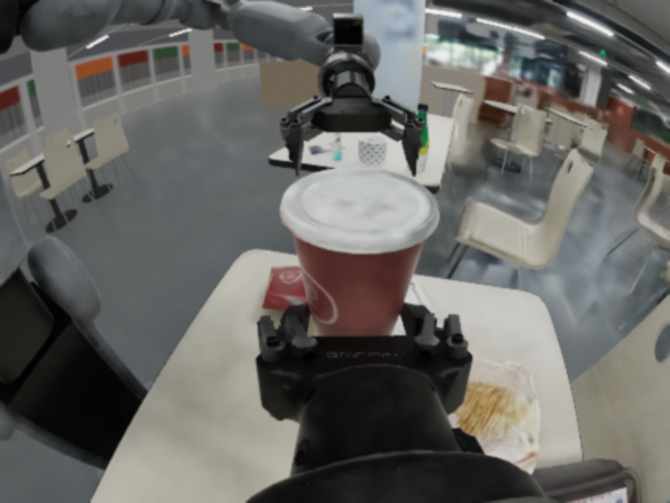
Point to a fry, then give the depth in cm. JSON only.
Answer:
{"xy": [469, 423], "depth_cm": 25.2}

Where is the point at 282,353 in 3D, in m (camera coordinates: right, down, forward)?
(-0.021, 0.041, 0.111)

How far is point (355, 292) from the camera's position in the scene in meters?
0.15

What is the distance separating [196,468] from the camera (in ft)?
0.79

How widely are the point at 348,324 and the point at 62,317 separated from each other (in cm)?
36.6

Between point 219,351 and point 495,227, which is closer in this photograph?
point 219,351

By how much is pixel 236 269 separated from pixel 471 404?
440mm

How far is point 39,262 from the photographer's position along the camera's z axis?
0.739 feet

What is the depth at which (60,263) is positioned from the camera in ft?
0.80

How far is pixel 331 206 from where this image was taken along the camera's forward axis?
0.15m

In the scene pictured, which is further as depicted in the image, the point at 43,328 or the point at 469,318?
the point at 469,318

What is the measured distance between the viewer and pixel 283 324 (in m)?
0.16

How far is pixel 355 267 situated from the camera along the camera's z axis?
14.1 cm

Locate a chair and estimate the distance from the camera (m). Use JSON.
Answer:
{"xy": [512, 239], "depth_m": 1.132}

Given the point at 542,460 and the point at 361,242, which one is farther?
the point at 542,460

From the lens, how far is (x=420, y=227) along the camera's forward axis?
0.13m

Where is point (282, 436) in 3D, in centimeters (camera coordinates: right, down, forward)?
(-6.0, 21.1, 28.2)

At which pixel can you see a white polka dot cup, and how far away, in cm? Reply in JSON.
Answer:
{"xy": [370, 153], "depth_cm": 84.9}

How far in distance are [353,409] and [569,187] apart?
51.82 inches

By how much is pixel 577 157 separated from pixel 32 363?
1647 millimetres
